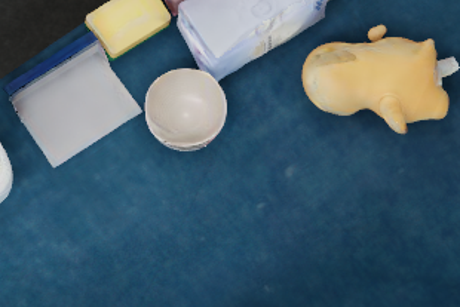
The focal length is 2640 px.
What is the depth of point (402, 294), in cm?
377.9
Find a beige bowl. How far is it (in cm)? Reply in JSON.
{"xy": [175, 103], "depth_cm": 381.3}
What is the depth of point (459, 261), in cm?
379.6
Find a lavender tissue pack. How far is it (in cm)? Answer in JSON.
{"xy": [238, 15], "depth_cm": 377.8}
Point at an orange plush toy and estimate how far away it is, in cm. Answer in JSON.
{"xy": [405, 70], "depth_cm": 377.3}
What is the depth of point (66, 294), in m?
3.750
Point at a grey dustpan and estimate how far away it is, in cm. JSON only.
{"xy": [82, 111], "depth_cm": 381.9}
